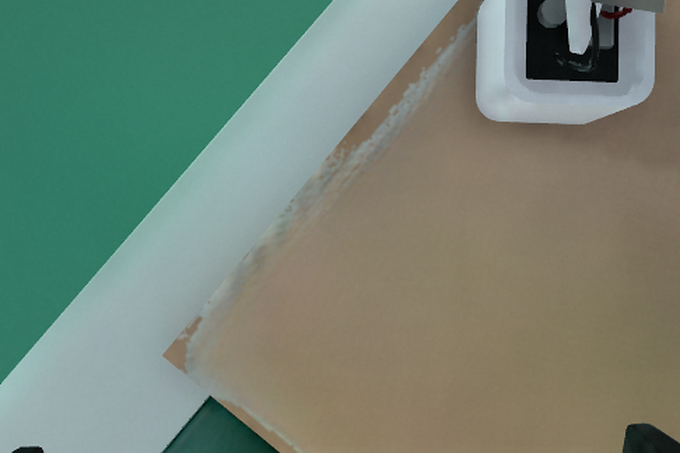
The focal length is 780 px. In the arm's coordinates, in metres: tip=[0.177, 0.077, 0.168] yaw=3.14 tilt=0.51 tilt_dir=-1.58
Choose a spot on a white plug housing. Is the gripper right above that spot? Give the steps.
White plug housing: pixel (565, 28)
Spot straight below the gripper: (336, 367)
Gap right in the image ≈ 0.051 m
Gap up in the image ≈ 0.074 m
Image right, in the arm's axes = (cos(yaw), sin(yaw)) = (cos(3.14), sin(3.14)) = (-1.000, 0.002)
Image up, in the arm's axes = (-sin(yaw), cos(yaw)) = (-0.002, -1.000)
Move = gap right × image right + gap up × image up = 0.051 × (-1.000, 0.002) + 0.074 × (-0.002, -1.000) = (-0.051, -0.074) m
Goal = tip + move = (0.177, 0.077) + (-0.051, -0.074) = (0.126, 0.003) m
Distance to move = √((-0.051)² + (-0.074)²) = 0.090 m
Lined up (within 0.02 m)? 0.090 ≥ 0.02, so no
